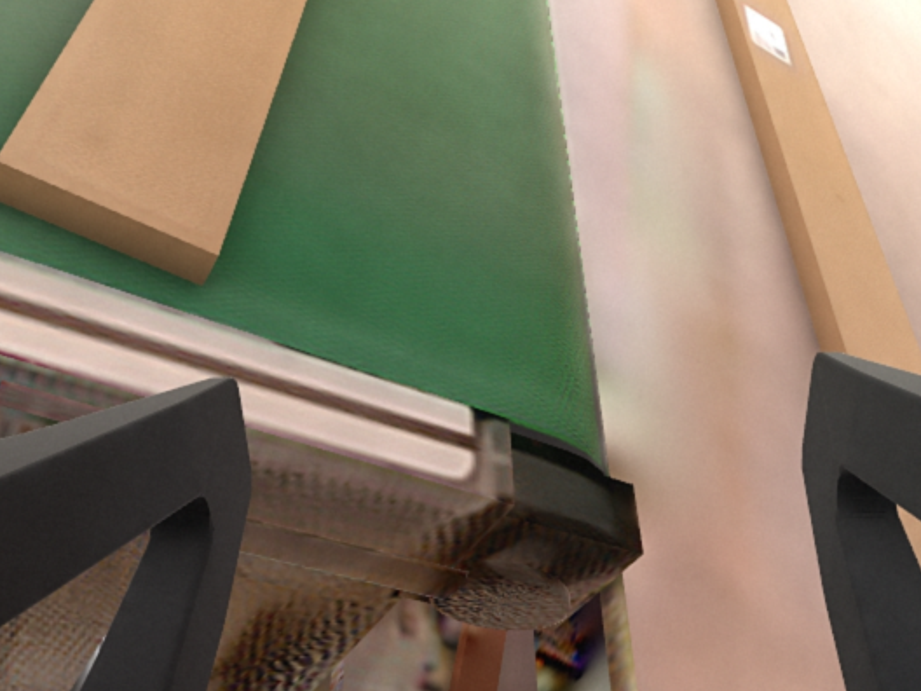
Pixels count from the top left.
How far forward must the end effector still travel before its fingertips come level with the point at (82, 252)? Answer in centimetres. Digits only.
28
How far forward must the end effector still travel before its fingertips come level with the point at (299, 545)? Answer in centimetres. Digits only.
24
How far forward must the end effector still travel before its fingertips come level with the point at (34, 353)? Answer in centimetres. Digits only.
22
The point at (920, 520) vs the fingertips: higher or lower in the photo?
lower
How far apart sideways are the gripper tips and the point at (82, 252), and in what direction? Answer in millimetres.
left 169
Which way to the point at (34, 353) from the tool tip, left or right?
left
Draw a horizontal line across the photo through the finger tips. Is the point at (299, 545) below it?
yep
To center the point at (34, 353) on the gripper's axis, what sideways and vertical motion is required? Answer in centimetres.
left 16; down 11
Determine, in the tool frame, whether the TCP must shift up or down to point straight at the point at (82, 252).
down
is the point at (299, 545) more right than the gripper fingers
nope
